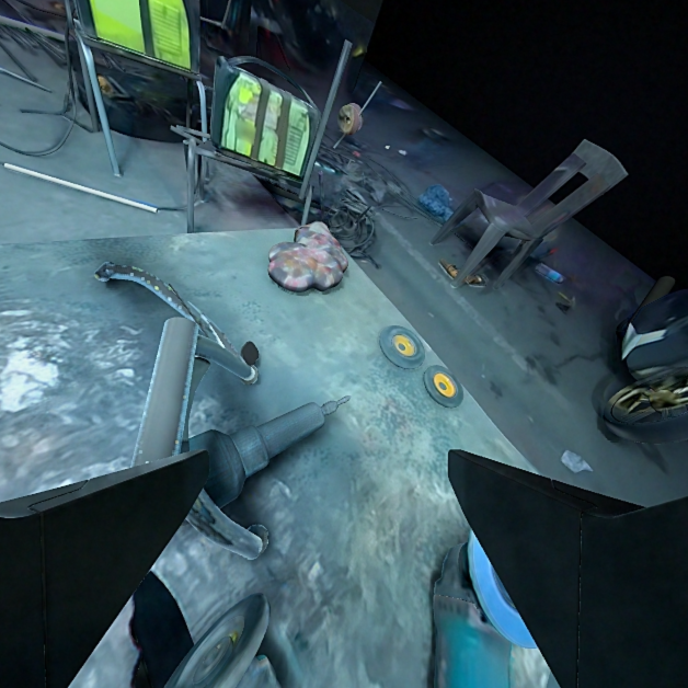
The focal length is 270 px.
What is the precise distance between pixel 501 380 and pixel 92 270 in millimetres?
1590

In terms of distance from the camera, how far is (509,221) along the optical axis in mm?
1533

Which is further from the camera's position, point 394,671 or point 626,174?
point 626,174

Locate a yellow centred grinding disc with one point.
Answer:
[412,353]

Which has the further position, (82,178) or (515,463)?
(82,178)

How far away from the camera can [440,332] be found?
57.31 inches

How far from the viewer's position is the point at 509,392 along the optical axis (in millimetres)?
1392

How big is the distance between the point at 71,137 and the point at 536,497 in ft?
5.373

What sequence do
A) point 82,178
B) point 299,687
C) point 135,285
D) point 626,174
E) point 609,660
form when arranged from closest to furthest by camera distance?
1. point 609,660
2. point 299,687
3. point 135,285
4. point 82,178
5. point 626,174

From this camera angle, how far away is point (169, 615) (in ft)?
1.546

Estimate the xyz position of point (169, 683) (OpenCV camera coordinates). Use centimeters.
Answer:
(-12.8, 24.9, 20.3)

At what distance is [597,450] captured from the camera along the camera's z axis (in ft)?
4.598

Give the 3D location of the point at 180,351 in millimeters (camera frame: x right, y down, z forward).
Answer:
(-118, 5, 199)

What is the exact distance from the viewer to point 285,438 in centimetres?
29.5

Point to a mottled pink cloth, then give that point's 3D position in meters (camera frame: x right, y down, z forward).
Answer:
(305,262), at (-0.068, -0.145, 0.488)

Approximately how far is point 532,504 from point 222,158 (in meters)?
1.087

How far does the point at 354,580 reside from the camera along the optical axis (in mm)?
291

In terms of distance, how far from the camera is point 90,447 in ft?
0.888

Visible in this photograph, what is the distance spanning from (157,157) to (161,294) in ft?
3.910
